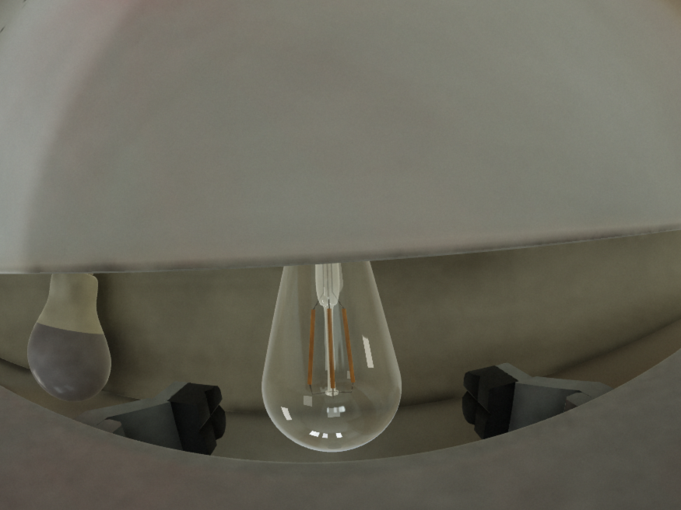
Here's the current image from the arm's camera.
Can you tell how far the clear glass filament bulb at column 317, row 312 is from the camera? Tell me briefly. The depth is 11 centimeters.
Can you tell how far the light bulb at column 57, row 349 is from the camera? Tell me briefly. The depth is 11 centimeters.
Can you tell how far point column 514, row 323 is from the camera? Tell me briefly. The depth is 16 centimeters.
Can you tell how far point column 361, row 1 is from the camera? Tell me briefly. The depth is 5 centimeters.
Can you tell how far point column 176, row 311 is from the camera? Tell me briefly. The depth is 16 centimeters.
